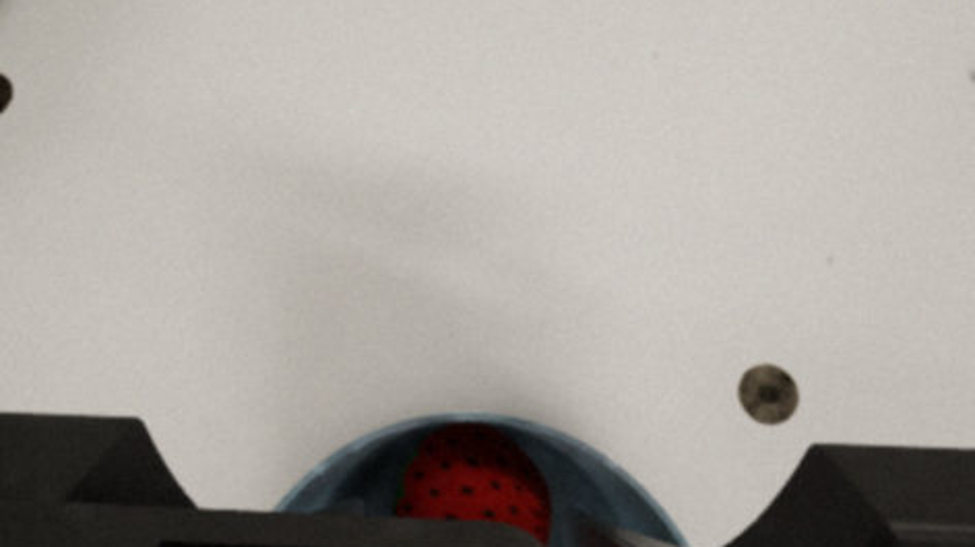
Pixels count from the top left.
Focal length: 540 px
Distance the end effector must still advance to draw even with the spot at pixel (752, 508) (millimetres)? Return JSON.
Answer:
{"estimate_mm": 18}
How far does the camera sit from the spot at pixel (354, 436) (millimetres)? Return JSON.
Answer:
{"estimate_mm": 180}
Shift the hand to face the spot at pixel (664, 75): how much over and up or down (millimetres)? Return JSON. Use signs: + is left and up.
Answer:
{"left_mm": -71, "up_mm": 109}
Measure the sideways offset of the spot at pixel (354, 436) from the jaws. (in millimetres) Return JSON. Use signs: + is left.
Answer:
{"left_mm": 37}
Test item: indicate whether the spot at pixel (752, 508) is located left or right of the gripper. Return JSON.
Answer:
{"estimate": "right"}
